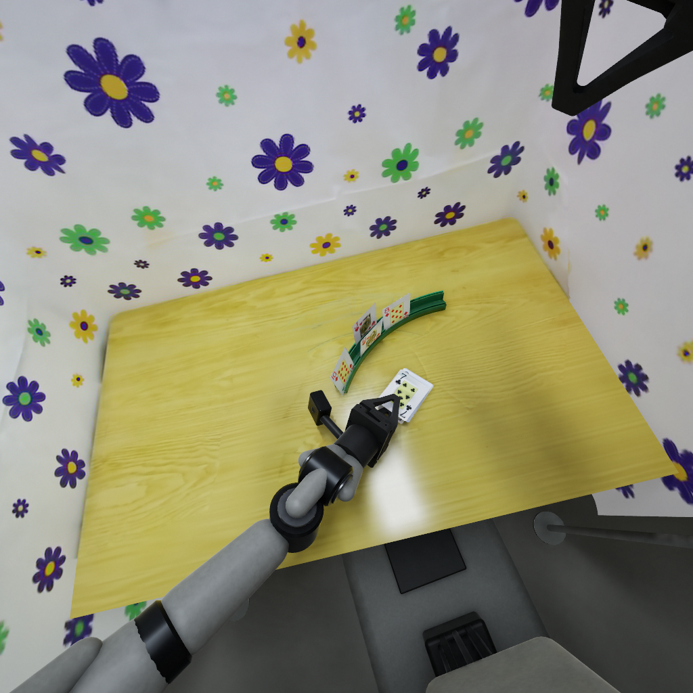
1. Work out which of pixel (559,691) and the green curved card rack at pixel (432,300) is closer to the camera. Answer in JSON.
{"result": "pixel (559,691)"}
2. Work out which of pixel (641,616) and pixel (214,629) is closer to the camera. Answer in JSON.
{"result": "pixel (214,629)"}
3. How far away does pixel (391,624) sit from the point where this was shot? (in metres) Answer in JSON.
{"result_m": 0.91}
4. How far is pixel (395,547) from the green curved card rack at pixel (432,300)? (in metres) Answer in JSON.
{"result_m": 0.74}
